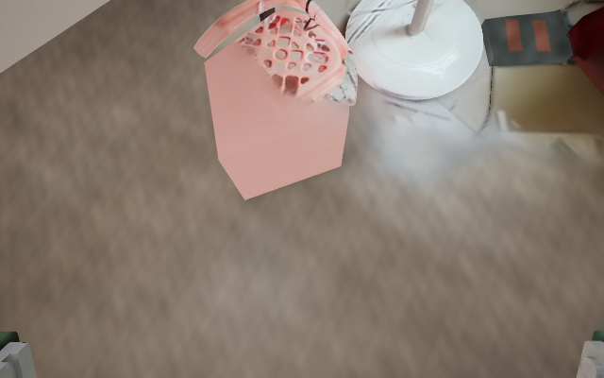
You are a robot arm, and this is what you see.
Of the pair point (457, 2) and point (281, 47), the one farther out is point (457, 2).
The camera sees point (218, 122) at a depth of 701 mm.
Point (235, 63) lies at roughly 739 mm from the camera.
